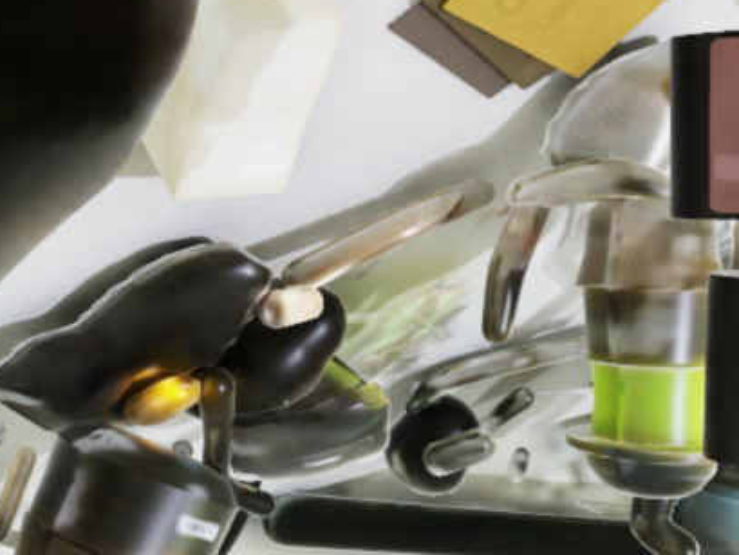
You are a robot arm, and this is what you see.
- How far apart, point to point, are the spot at pixel (611, 102) and the spot at pixel (517, 239)?
(A) 45 mm
(B) 10 mm
(C) 21 mm
(D) 96 mm
- A
- What's the depth to the rod @ (555, 536)?
(A) 259 mm
(B) 505 mm
(C) 983 mm
- B
- Depth of the spot at pixel (454, 210) from the viewer?
(A) 345 mm
(B) 1329 mm
(C) 541 mm
(D) 848 mm
- A
- Of the spot at pixel (398, 438) and the spot at pixel (519, 228), which is a longer way from the camera?
(A) the spot at pixel (398, 438)
(B) the spot at pixel (519, 228)
- A
- Give me the range from the camera to the spot at pixel (391, 75).
(A) 313 mm
(B) 586 mm
- A
- how far is it the rod @ (555, 536) to the spot at pixel (454, 210)
(A) 212 mm
(B) 423 mm
(C) 106 mm
(D) 845 mm
- A
